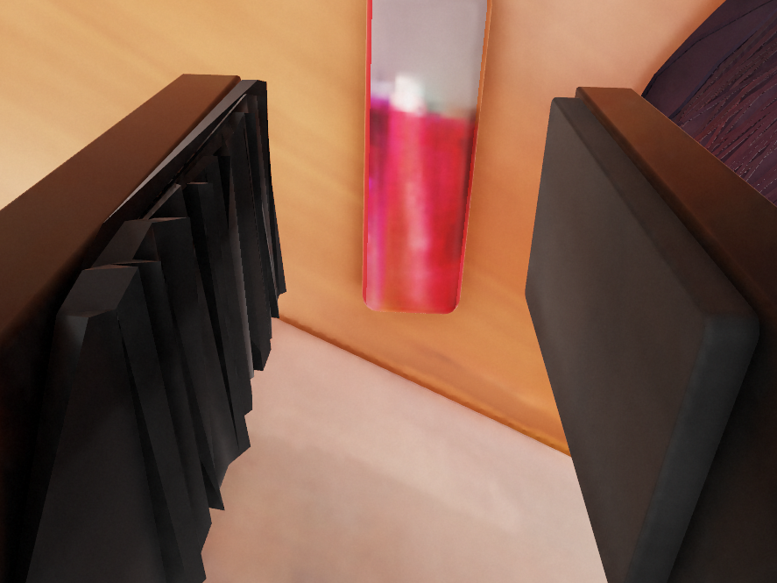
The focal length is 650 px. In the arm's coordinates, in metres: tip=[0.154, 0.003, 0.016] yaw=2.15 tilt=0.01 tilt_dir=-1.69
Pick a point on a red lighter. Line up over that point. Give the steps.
Red lighter: pixel (438, 127)
Going straight down, the gripper lands at: (408, 108)
Offset right in the image ≈ 0.006 m
Offset up in the image ≈ -0.004 m
Image right, in the arm's axes = (cos(yaw), sin(yaw)) = (cos(2.15), sin(2.15)) = (-0.547, 0.837)
Image up, in the arm's axes = (-sin(yaw), cos(yaw)) = (-0.837, -0.547)
Move = offset right × image right + offset up × image up = 0.006 × (-0.547, 0.837) + (-0.004) × (-0.837, -0.547) = (0.000, 0.007) m
Target = tip + move = (0.154, 0.003) + (0.000, 0.007) = (0.154, 0.010) m
Distance to move = √(0.000² + 0.007²) = 0.007 m
Lined up before the move (within 0.02 m)? 0.007 < 0.02, so yes
